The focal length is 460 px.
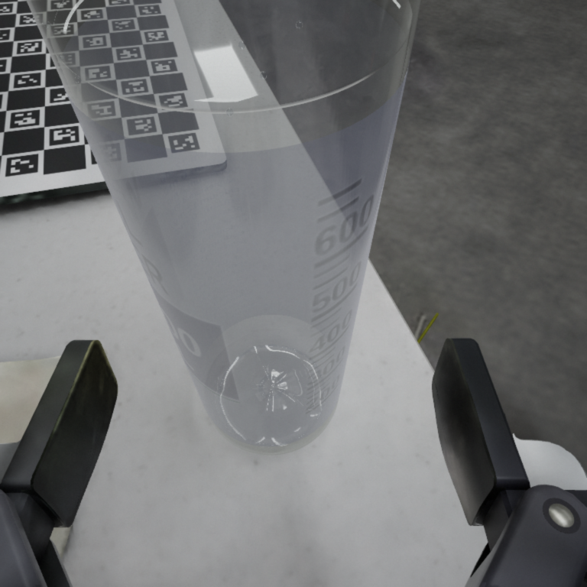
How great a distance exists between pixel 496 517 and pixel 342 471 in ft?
0.493

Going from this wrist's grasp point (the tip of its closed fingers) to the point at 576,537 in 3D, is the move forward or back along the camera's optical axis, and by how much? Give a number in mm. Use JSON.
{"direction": "back", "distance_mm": 54}

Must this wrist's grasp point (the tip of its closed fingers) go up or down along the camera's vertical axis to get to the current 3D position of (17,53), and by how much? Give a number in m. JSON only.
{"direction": "up", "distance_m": 0.238}

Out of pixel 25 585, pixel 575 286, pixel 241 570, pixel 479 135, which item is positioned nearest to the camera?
pixel 25 585

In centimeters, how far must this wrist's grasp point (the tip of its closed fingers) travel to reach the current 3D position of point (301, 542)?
13.6

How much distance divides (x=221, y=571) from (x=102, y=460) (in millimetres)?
81

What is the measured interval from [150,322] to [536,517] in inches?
9.54

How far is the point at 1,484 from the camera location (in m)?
0.084

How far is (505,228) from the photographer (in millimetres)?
1496

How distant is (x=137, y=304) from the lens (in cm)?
28.8

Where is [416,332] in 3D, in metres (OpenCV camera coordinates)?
(0.344, 0.110, 1.270)

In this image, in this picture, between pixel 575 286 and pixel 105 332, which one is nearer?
pixel 105 332

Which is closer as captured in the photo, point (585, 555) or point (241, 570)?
point (585, 555)

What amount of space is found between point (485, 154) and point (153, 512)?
5.903ft

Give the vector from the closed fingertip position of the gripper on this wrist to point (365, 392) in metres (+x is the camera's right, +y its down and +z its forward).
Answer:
(0.045, 0.046, 0.126)

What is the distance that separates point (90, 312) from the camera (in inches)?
11.19

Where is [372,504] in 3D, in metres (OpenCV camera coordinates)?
(0.038, 0.102, 0.221)

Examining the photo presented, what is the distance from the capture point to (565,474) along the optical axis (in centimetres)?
8.7

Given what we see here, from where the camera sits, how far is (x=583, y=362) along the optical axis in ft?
3.992

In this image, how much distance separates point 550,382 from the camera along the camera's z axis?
1184mm

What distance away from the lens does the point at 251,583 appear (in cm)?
20.2

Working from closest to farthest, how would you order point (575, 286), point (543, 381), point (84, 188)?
point (84, 188)
point (543, 381)
point (575, 286)

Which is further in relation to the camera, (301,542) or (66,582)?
(301,542)

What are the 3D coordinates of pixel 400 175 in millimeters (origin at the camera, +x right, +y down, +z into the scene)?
(385, -426, 1644)

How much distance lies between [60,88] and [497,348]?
1.180 metres

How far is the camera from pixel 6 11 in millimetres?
480

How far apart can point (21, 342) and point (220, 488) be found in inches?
5.94
